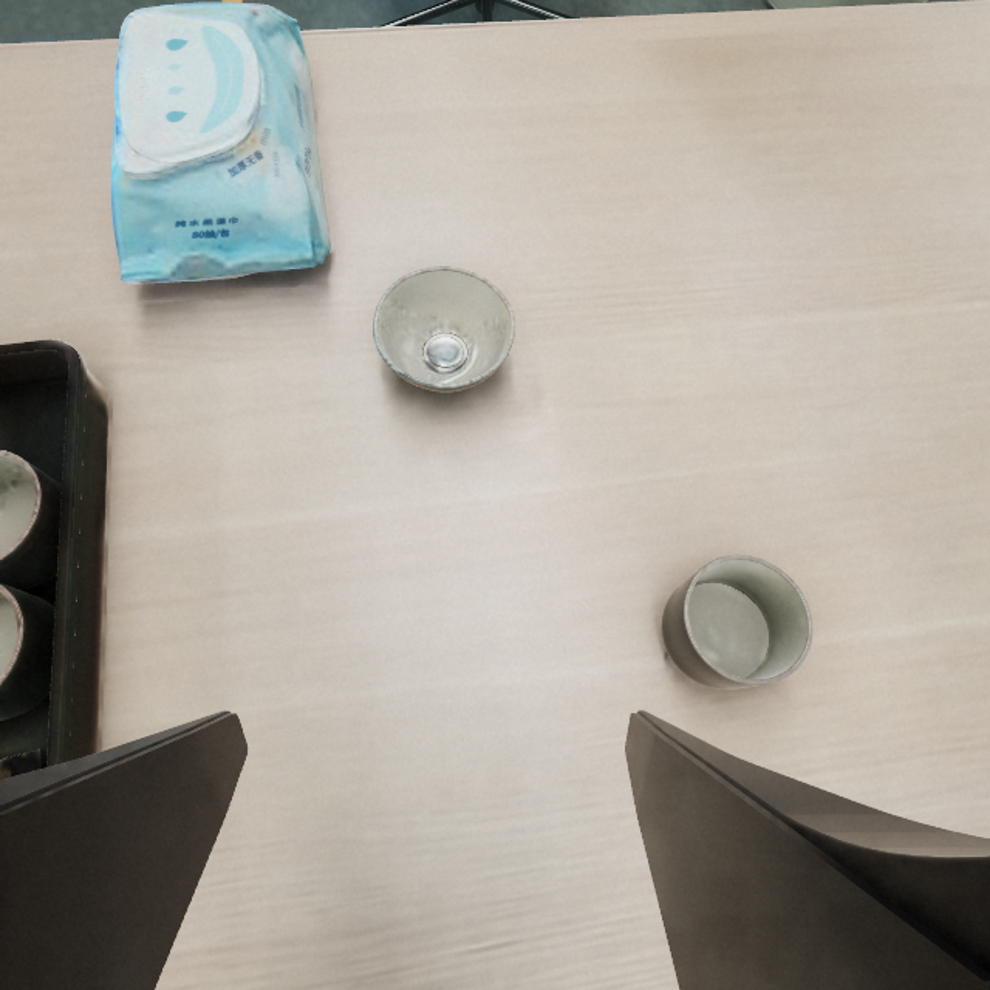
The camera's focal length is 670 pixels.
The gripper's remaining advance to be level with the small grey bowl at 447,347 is 270 mm.
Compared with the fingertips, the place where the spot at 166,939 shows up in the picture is lower.
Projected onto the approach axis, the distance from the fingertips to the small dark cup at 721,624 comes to 151 mm.
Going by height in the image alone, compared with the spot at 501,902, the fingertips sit higher.
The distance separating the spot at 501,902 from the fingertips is 204 mm.
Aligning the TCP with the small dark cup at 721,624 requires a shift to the right.
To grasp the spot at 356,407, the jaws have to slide left.
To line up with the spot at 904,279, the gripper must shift right.
